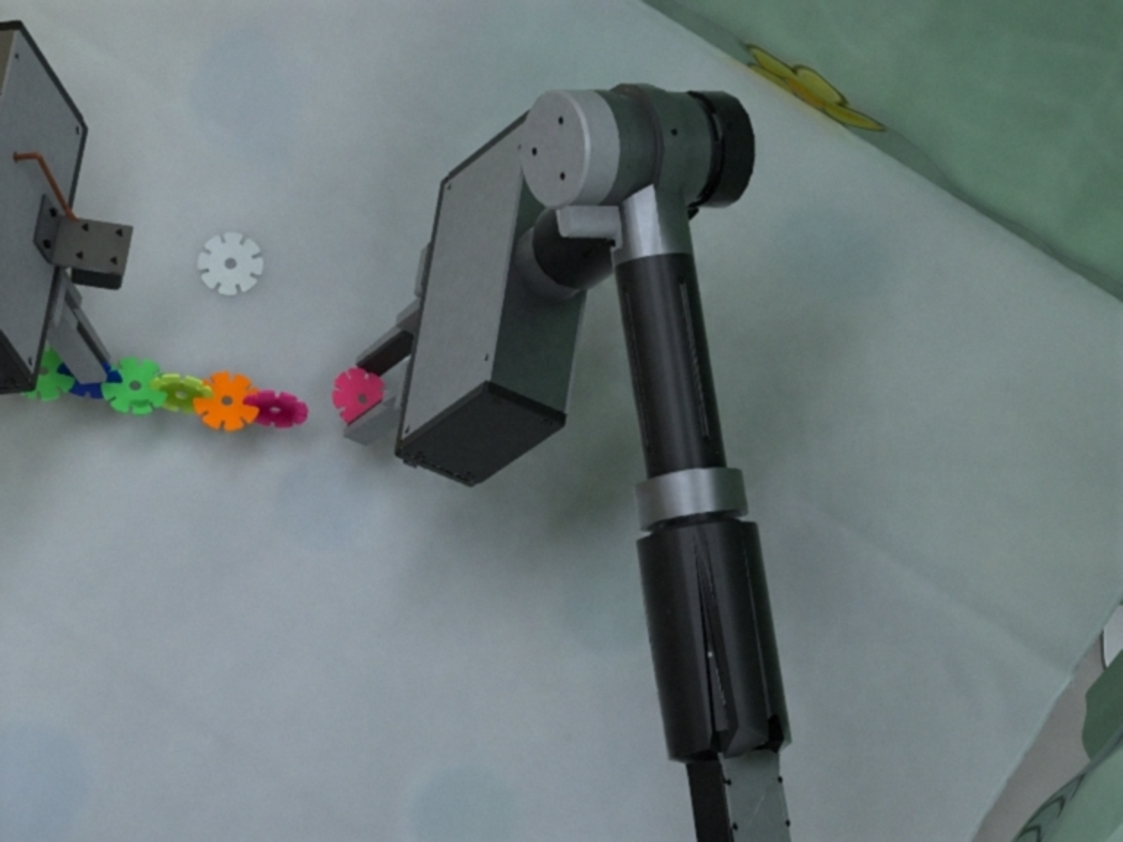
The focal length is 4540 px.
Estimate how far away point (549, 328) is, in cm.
206.1
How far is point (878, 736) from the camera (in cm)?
222.5
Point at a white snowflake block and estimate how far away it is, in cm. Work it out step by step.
Position in the image: (234, 246)
Edges: (197, 263), (262, 263)
Apparent size = 262 - 197 = 65 px
Actual size ≈ 3.2 cm
Depth = focal length · actual size / apparent size = 4540 · 3.2 / 65 = 223.5 cm
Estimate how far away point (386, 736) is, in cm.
221.2
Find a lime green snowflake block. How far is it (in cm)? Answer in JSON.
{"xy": [177, 385], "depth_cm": 219.6}
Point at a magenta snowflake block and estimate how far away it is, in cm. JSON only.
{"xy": [287, 407], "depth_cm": 220.1}
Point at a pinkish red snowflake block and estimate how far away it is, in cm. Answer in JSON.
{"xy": [347, 399], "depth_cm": 220.1}
